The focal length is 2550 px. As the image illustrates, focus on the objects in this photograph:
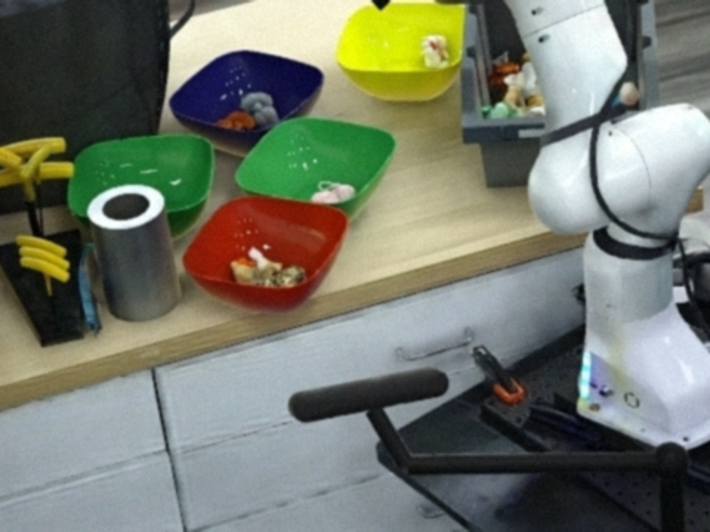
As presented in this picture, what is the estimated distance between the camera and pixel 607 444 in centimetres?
326.1

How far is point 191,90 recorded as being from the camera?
3767 millimetres

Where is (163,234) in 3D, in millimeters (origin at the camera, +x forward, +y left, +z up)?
(3376, 253, 42)

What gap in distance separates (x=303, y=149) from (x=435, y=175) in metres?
0.19

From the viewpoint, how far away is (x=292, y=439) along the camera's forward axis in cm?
354.6

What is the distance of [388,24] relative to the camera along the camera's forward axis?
12.765 feet

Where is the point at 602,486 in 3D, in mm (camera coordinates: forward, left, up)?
(3206, -312, -279)

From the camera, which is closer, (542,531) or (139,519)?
(542,531)

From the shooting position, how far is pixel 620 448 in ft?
10.63

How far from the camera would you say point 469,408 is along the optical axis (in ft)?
11.08

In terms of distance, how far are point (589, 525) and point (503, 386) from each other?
27.7 centimetres

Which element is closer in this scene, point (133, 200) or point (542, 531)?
point (542, 531)

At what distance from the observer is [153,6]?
364.0 cm

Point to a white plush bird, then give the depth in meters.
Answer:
[432, 45], 3.842 meters

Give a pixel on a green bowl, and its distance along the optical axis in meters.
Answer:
[323, 148], 3.646 meters

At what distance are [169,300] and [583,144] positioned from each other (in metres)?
0.68

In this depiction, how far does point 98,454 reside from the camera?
136.65 inches

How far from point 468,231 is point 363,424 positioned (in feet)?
1.02

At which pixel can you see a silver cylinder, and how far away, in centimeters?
(133, 278), 338.3 centimeters

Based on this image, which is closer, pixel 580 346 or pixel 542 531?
pixel 542 531
